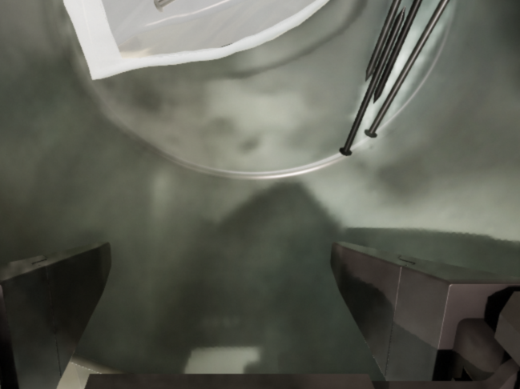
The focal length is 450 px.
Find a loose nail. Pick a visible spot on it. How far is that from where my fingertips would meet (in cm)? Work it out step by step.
Where the fingertips would meet: pixel (220, 250), depth ~ 17.7 cm
Loose nail: pixel (384, 58), depth ~ 19.3 cm
Ahead = object depth - fingertip depth = 19.3 - 17.7 = 1.6 cm
Right of the fingertips ~ 7.0 cm
Down from the fingertips ~ -8.0 cm
Total distance = sqrt(ahead**2 + right**2 + down**2) = sqrt(1.6**2 + 7.0**2 + (-8.0)**2) = 10.7 cm
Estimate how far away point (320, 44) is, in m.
0.196
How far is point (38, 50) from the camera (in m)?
0.193
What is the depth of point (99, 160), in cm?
22.0
